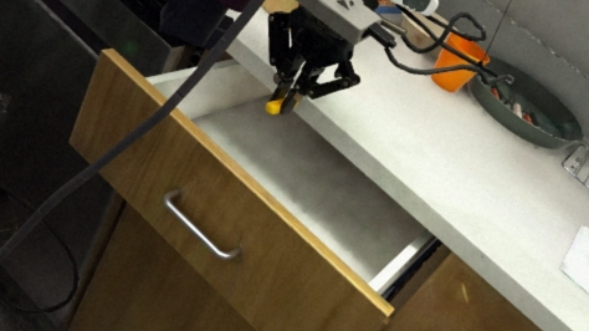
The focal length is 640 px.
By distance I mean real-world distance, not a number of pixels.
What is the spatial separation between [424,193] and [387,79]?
0.27 metres

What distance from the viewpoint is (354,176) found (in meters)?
1.06

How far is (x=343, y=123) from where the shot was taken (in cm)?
82.9

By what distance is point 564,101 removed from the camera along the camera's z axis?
1257 millimetres

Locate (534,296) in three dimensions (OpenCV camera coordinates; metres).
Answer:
(0.278, 0.152, 0.736)

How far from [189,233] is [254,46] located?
0.888ft

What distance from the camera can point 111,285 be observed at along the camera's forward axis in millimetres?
1186

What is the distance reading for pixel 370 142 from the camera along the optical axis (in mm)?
826

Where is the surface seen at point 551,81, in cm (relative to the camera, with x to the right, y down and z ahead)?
(50.7, -16.6, 126.1)

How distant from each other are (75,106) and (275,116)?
0.32m

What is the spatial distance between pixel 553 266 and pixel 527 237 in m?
0.05

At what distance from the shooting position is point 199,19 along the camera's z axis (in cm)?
35.0

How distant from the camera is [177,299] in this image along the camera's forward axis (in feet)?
3.60

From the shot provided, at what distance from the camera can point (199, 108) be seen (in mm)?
963

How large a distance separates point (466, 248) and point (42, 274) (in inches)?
33.68

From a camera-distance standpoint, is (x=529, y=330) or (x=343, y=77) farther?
(x=529, y=330)

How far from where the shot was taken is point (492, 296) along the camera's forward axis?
78.6 cm

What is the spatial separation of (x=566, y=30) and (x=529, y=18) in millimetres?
74

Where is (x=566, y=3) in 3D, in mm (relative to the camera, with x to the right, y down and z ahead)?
(522, -311, 1228)
